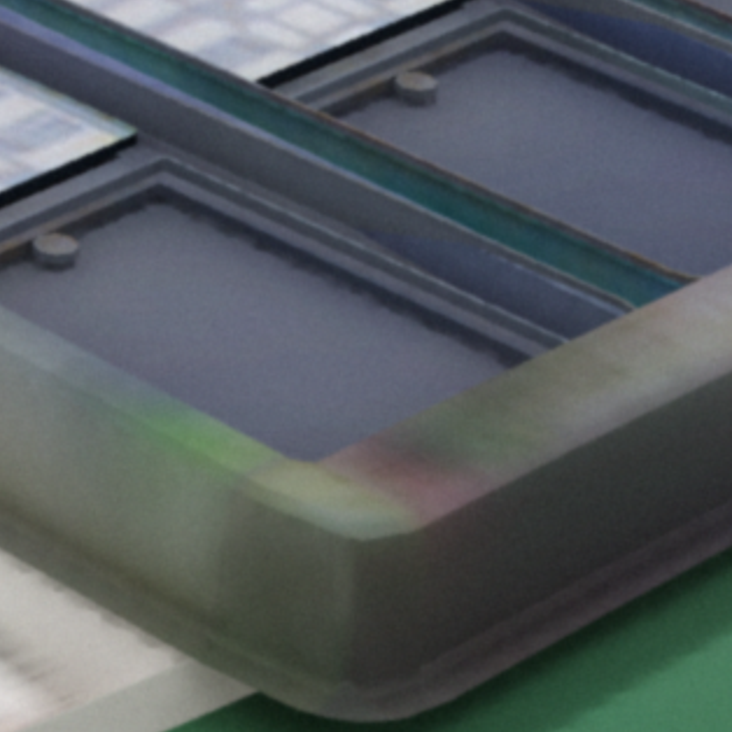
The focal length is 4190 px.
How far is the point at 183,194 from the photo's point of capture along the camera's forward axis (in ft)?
1.545

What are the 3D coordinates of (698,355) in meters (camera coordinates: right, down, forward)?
(0.033, -0.001, 0.418)

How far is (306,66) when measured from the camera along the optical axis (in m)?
0.502

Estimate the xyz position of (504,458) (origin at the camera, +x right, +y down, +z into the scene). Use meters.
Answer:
(0.013, 0.009, 0.397)

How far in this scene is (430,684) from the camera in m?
0.392

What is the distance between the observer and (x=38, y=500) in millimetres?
407

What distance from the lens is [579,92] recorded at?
0.509 metres

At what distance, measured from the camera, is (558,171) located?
489 millimetres

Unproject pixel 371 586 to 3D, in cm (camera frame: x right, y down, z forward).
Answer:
(0.1, 2.0, 38.6)

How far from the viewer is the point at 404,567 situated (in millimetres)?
387

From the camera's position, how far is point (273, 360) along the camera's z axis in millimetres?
444

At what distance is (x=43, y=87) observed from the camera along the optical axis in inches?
19.21
